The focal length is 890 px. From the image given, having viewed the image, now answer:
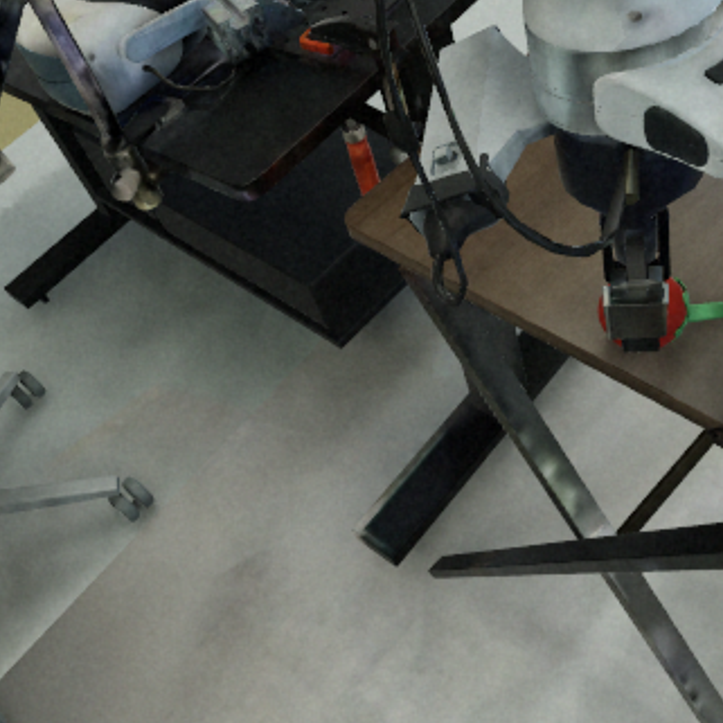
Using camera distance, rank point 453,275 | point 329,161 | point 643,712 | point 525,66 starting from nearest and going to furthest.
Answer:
point 525,66
point 453,275
point 643,712
point 329,161

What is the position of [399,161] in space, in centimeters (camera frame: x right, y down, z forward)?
(3.2, -17.4, 76.7)

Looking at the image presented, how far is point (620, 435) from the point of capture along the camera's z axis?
1.341 m

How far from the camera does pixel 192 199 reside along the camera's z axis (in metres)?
1.529

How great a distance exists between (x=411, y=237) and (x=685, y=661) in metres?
0.524

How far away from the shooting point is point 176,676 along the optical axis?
1.288 m

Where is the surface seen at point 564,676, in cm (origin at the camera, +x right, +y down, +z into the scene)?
(25.5, 39.9, 115.5)

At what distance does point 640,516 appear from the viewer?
33.37 inches

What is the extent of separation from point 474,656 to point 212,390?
2.210 feet

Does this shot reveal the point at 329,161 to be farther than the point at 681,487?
Yes

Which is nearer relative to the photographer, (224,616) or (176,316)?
(224,616)

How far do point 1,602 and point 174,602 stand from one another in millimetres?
313

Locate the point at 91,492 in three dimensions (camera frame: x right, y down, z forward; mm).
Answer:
(-431, 207, 1410)

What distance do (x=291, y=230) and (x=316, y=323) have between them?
0.152m

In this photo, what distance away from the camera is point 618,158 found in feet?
1.397

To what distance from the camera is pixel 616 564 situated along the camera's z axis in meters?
0.707

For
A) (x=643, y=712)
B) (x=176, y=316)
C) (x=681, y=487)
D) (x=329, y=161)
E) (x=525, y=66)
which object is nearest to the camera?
(x=525, y=66)

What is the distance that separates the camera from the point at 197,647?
130.8 cm

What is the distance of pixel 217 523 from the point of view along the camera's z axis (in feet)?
4.691

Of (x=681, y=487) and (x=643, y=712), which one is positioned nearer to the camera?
(x=643, y=712)

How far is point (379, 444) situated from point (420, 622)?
11.95 inches

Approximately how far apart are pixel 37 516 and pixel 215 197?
0.633 meters

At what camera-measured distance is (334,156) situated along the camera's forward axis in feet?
4.921
